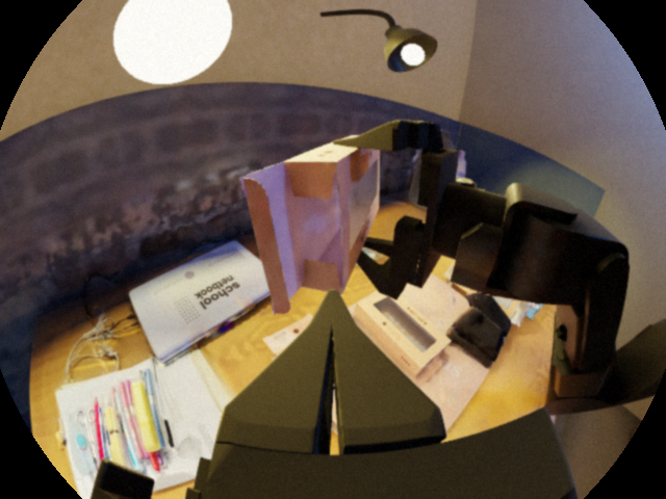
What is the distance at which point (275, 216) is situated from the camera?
142 millimetres

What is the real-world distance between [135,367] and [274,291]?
1.229 feet

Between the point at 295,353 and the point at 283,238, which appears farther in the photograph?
the point at 283,238

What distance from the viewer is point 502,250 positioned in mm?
126

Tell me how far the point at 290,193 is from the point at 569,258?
0.617ft

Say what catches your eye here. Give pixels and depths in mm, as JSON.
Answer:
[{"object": "folded black garment", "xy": [482, 329], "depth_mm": 409}, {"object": "yellow highlighter", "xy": [110, 410], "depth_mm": 197}, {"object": "closed laptop", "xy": [165, 321], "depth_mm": 363}, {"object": "cream paper sheet", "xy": [197, 349], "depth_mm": 357}, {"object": "printed paper sheets", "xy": [194, 426], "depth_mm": 245}, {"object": "beige window box", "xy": [412, 333], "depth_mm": 410}]

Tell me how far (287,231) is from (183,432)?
0.340 metres

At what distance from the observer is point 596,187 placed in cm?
77.2

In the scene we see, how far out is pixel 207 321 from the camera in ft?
1.270

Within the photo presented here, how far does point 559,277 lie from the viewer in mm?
110

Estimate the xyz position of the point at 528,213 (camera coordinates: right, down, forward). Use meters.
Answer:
(0.121, -0.022, 0.116)

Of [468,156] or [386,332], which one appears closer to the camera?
[386,332]

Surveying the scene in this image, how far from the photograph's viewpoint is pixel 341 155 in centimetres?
14.7

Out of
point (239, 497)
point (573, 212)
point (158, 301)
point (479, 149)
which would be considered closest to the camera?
point (239, 497)

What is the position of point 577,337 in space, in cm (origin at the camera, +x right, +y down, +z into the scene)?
(21.3, 7.7, 12.6)

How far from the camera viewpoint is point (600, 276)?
0.296ft

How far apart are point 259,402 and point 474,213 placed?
15.5cm

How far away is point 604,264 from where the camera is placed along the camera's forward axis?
0.088 meters
